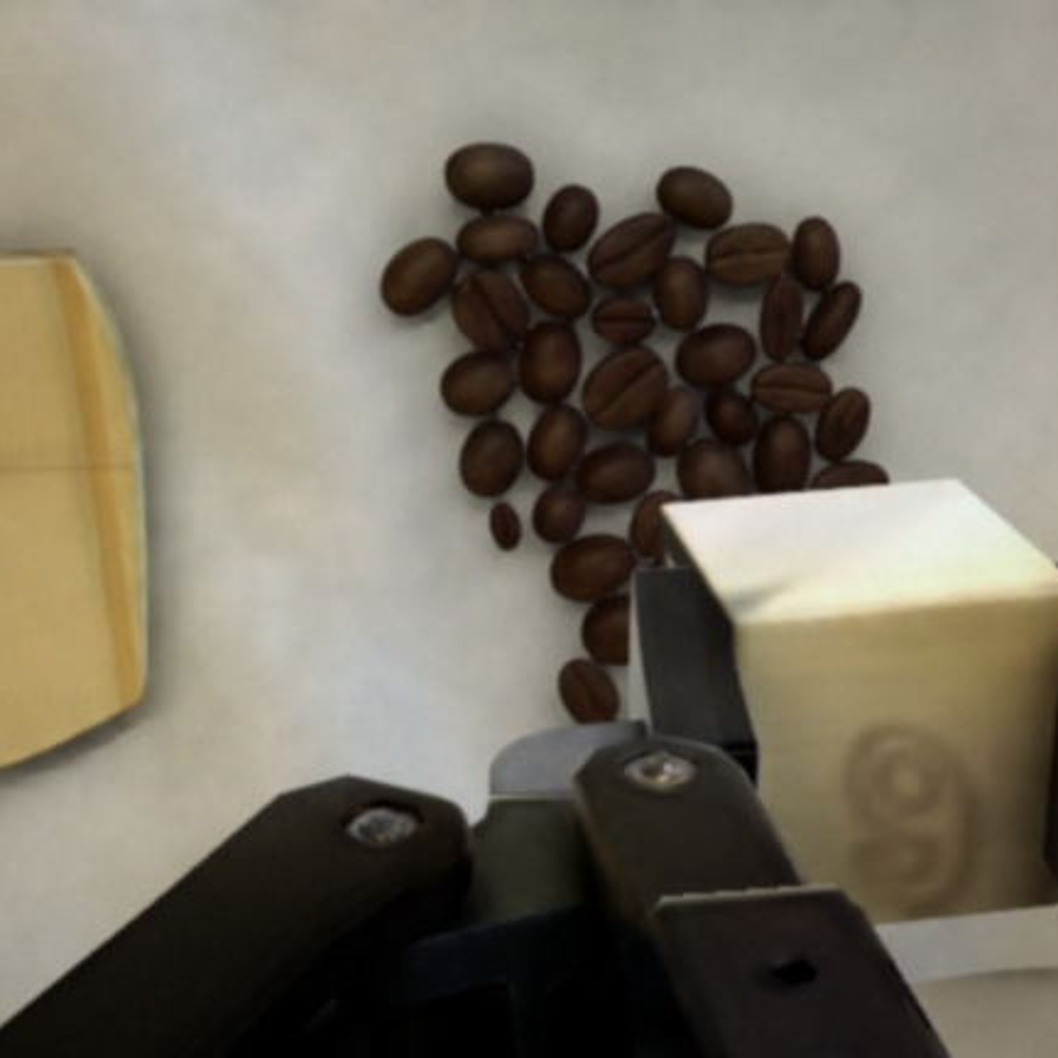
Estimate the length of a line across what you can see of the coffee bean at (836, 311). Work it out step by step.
Actual span ≈ 1.1 cm
Edges: (808, 359), (854, 282)
Span in pixels = √((854 − 808)² + (359 − 282)²) = 90 px
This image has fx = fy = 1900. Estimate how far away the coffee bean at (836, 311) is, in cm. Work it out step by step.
Distance = focal length × actual span / span in pixels = 1900 × 1.1 / 90 = 23.2 cm
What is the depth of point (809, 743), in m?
0.154
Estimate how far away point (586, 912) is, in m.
0.120
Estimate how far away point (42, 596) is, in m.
0.243
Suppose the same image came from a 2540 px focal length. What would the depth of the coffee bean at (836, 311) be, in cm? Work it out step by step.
Distance = focal length × actual span / span in pixels = 2540 × 1.1 / 90 = 31.0 cm
